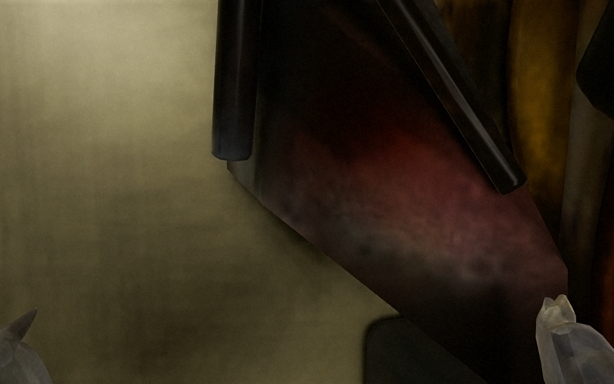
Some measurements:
depth of the small black tripod near (499, 161) ... 10 centimeters.
spatial distance point (550, 84) to the small black tripod near (499, 161) ... 5 centimeters.
camera-to-point (364, 20) distance ... 13 centimeters.
point (321, 188) z-depth ... 14 centimeters.
point (250, 189) z-depth ... 17 centimeters.
